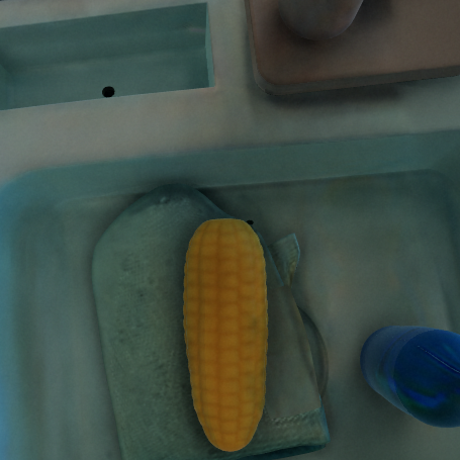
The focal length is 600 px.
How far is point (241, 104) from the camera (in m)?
0.22
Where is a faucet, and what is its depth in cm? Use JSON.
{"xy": [396, 21], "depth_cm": 21.5}
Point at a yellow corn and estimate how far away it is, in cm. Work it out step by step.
Position in the image: (241, 303)
Edges: (225, 218), (225, 450)
Size in the image = 450 - 218 = 232 px
Actual size ≈ 8.8 cm
Depth = focal length × actual size / size in the image = 600 × 8.8 / 232 = 22.8 cm
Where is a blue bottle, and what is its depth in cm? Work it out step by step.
Position in the image: (436, 389)
Edges: (409, 415), (433, 328)
Size in the image = √((433 - 409)² + (415 - 328)²) = 90 px
Actual size ≈ 3.1 cm
Depth = focal length × actual size / size in the image = 600 × 3.1 / 90 = 20.7 cm
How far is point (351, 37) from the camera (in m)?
0.21
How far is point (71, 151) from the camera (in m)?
0.22
